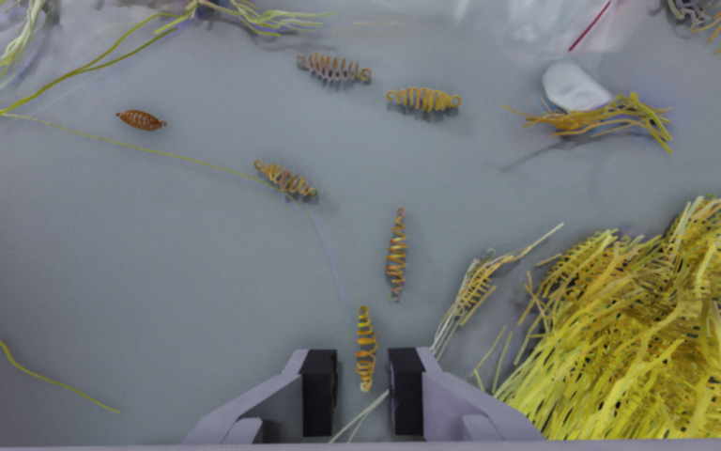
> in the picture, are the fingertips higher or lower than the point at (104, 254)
lower
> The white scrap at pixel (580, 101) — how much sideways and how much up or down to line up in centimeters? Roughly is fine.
right by 9 centimetres and up by 10 centimetres
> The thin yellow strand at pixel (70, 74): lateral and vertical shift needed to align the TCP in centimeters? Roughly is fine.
left by 12 centimetres and up by 12 centimetres
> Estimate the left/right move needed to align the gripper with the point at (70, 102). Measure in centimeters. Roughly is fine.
left by 13 centimetres
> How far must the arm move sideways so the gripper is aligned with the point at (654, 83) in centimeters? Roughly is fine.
right by 13 centimetres
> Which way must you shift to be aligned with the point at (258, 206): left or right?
left
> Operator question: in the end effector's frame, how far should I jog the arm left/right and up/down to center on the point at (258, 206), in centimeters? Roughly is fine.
left by 5 centimetres and up by 6 centimetres
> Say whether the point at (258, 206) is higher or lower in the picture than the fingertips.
higher
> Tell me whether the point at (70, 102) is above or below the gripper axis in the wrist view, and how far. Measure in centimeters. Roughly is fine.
up by 11 centimetres
